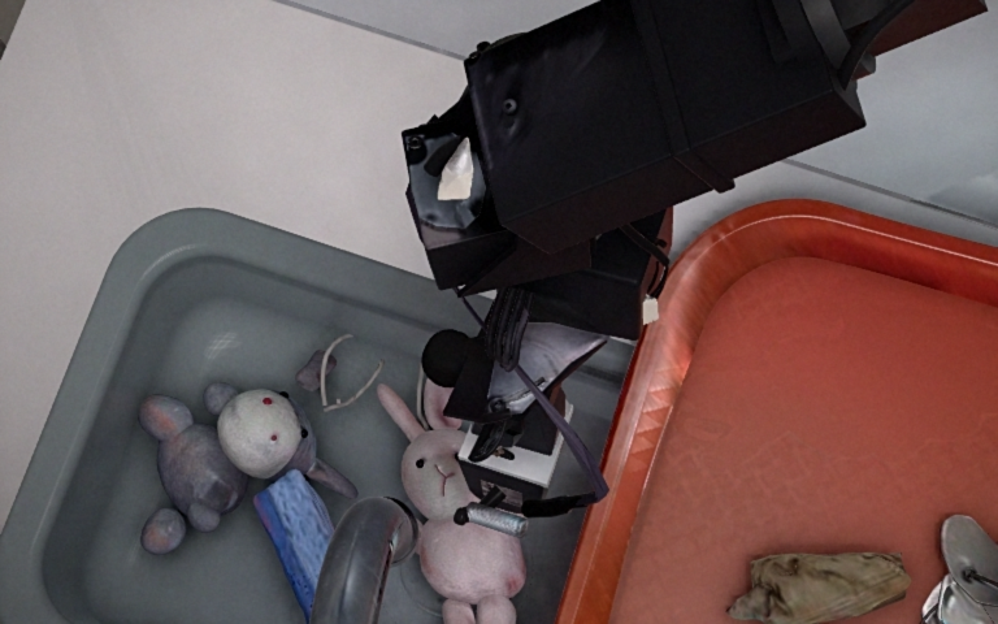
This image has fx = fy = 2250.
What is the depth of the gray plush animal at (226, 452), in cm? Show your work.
Actual span ≈ 6.5 cm
Edge pixels: (157, 469), (314, 432)
Apparent span = √((314 − 157)² + (469 − 432)²) = 161 px
Distance from the camera = focal length × actual span ÷ apparent span = 2250 × 6.5 ÷ 161 = 90.8 cm
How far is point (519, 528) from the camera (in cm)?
68.9
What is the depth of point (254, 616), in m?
0.882
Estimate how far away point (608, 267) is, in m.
0.632
